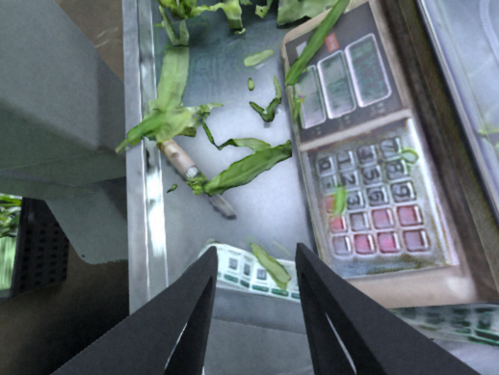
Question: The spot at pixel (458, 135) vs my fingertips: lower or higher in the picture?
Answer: The spot at pixel (458, 135) is higher in the picture.

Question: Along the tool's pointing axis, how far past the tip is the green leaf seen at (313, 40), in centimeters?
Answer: 21.1 cm forward.

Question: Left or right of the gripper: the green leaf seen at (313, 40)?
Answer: Right, as far as I can tell.

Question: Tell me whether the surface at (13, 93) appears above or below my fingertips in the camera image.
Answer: The surface at (13, 93) appears above the fingertips in the camera image.

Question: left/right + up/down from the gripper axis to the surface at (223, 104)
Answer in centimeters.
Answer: The gripper should go 4.5 cm left and 5.7 cm up.

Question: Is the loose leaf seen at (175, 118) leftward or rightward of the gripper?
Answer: Left, judging by the image.

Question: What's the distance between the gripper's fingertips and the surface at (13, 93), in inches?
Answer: Estimated at 10.5 in.

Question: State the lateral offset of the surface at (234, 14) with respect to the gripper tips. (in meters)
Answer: It's 0.030 m left.

